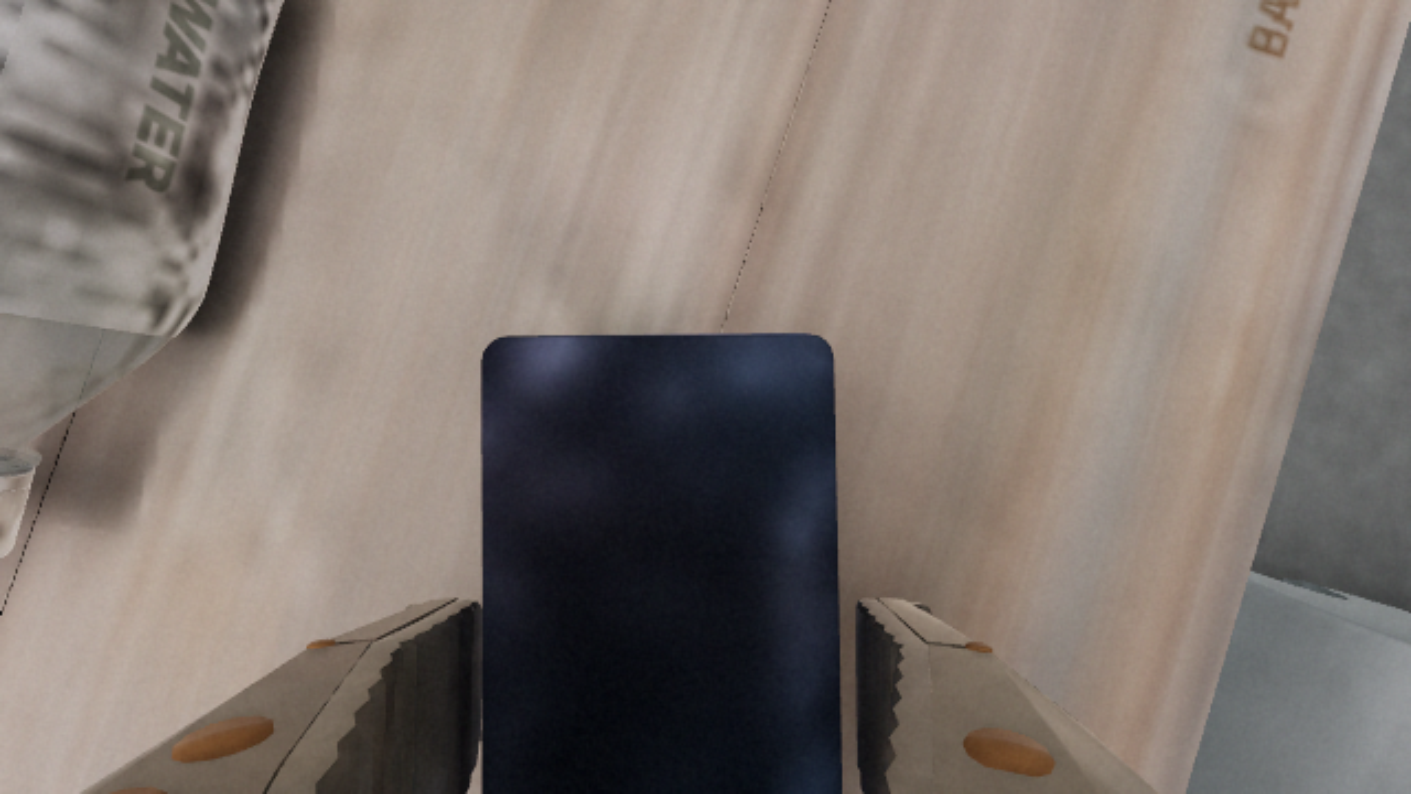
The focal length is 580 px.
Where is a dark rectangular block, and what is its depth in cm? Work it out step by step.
Position in the image: (636, 475)
Edges: (483, 563), (837, 563)
Size in pixels = 837 - 483 = 354 px
Physical size: about 5.8 cm
Depth = focal length * physical size / size in pixels = 580 * 5.8 / 354 = 9.5 cm
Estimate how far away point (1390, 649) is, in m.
0.338
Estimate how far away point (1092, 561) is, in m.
0.146
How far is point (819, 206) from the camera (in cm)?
15.0
